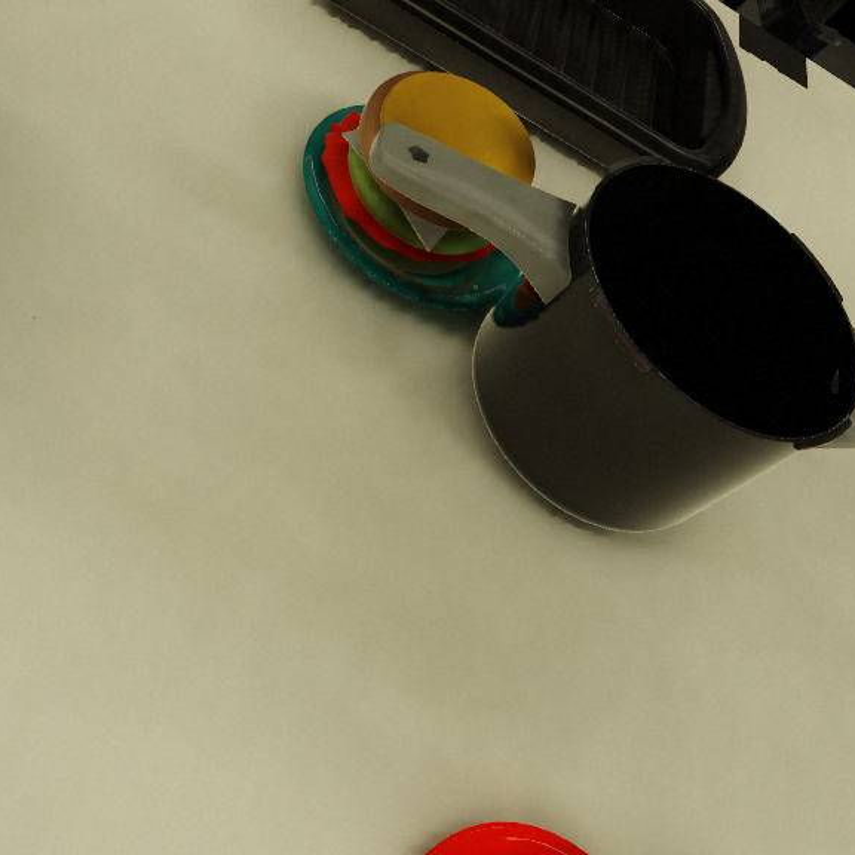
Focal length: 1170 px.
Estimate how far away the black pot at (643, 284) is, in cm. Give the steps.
True span ≈ 12.1 cm
Edges: (473, 353), (774, 218)
Span in the image = √((774 - 473)² + (353 - 218)²) = 330 px
Depth = focal length · true span / span in the image = 1170 · 12.1 / 330 = 42.9 cm
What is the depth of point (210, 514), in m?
0.362
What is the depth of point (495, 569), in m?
0.401
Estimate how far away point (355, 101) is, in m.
0.494
